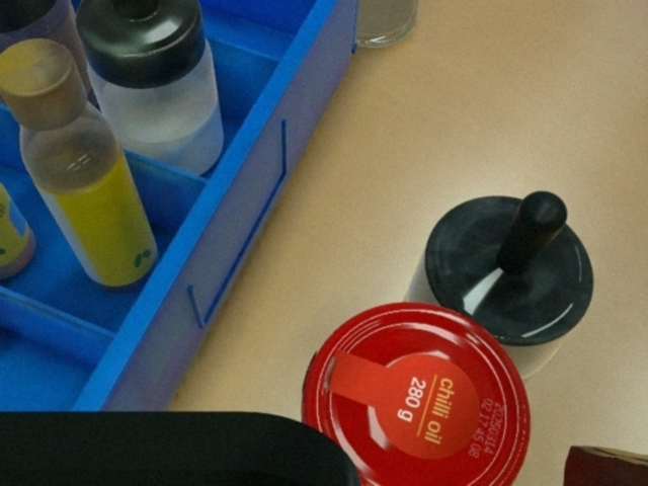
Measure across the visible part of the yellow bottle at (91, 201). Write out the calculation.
True size: about 3.6 cm
Edge pixels: (53, 215), (135, 186)
Size in the image = sqrt((135 - 53)^2 + (215 - 186)^2) = 87 px
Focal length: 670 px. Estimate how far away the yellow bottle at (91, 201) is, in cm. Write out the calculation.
Depth = focal length * true size / size in the image = 670 * 3.6 / 87 = 27.7 cm
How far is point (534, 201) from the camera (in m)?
0.214
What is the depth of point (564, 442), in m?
0.325
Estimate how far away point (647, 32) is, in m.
0.470
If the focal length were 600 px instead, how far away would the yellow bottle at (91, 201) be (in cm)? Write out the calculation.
Depth = focal length * true size / size in the image = 600 * 3.6 / 87 = 24.8 cm
